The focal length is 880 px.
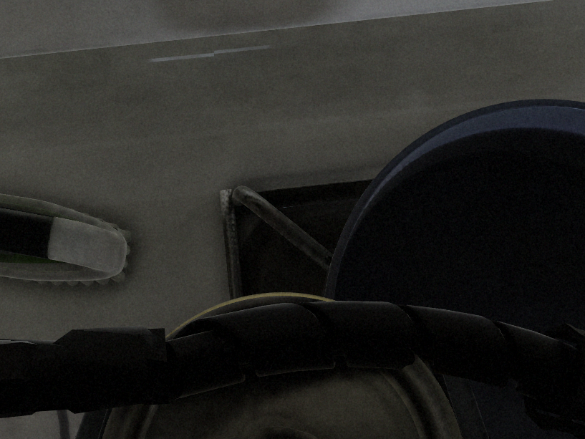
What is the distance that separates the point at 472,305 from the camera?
1.300 ft

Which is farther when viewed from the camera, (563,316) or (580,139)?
(563,316)

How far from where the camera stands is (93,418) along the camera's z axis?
0.501 feet

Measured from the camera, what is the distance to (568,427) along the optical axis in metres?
0.14

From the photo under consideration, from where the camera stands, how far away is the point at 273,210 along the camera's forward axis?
40.6 cm

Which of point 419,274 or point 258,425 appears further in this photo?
point 419,274

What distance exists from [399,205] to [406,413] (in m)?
0.27

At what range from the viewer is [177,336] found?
0.12 meters

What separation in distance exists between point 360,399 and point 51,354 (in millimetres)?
46

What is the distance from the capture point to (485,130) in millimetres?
355

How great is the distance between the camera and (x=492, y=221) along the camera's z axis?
402mm

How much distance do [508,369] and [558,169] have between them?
28.4 cm

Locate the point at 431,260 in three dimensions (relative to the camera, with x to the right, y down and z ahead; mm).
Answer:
(63, 18, 399)

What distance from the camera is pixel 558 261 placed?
39.9cm

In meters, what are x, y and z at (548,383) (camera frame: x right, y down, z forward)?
(0.040, 0.025, 0.136)

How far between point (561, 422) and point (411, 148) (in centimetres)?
19.9

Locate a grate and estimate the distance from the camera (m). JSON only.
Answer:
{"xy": [263, 206], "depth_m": 0.406}

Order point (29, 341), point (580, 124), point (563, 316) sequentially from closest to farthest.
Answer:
point (29, 341), point (580, 124), point (563, 316)
